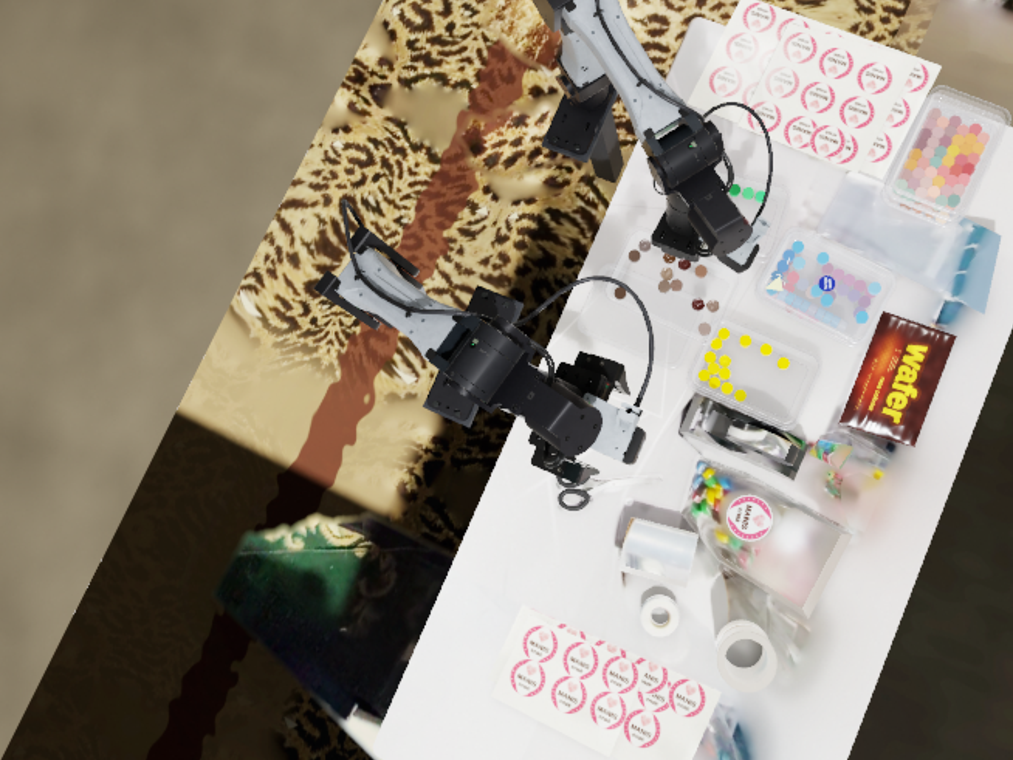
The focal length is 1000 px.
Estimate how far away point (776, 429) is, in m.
1.409
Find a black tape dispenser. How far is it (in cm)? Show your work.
Location: (748, 431)
Edge pixels: (687, 412), (802, 462)
Apparent span = √((802 − 687)² + (462 − 412)²) = 125 px
Real span ≈ 17.8 cm
Distance = focal length × real span / apparent span = 1000 × 17.8 / 125 = 142.4 cm
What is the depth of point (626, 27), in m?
1.152
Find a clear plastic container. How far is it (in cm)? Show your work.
Location: (956, 130)
Edge pixels: (924, 204), (974, 97)
Apparent span = √((974 − 924)² + (204 − 97)²) = 118 px
Real span ≈ 17.5 cm
Distance = focal length × real span / apparent span = 1000 × 17.5 / 118 = 148.3 cm
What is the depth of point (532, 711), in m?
1.454
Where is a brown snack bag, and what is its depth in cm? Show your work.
Location: (900, 353)
Edge pixels: (876, 434), (919, 323)
Apparent span = √((919 − 876)² + (434 − 323)²) = 119 px
Real span ≈ 17.6 cm
Distance = focal length × real span / apparent span = 1000 × 17.6 / 119 = 147.9 cm
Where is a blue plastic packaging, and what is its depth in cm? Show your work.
Location: (978, 277)
Edge pixels: (963, 303), (980, 225)
Apparent span = √((980 − 963)² + (303 − 225)²) = 80 px
Real span ≈ 11.6 cm
Distance = focal length × real span / apparent span = 1000 × 11.6 / 80 = 145.0 cm
